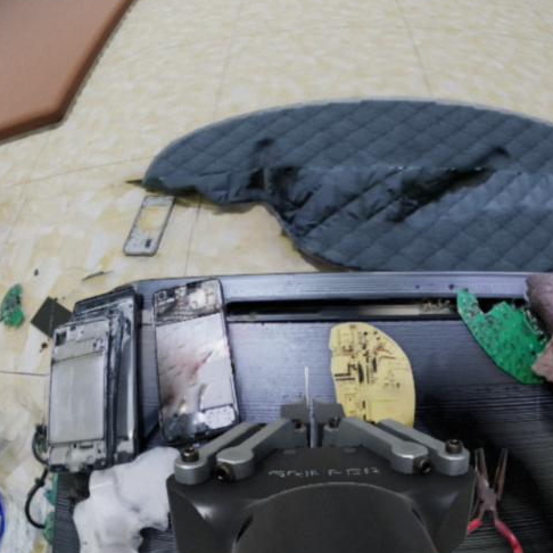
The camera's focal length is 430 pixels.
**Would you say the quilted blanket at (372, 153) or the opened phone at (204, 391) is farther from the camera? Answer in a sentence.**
The quilted blanket sits farther back.

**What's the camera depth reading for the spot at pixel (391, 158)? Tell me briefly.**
0.730 m.

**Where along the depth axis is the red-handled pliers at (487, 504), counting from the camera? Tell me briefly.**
About 0.280 m from the camera.

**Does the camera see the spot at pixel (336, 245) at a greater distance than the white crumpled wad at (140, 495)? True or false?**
True.

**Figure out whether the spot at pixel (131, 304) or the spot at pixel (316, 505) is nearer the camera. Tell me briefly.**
The spot at pixel (316, 505), by the look of it.

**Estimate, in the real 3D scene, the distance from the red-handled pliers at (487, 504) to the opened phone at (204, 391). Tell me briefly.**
Somewhere around 0.262 m.

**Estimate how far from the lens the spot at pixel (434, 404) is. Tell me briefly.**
Around 0.333 m.

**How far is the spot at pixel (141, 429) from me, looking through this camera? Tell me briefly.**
0.359 m from the camera.

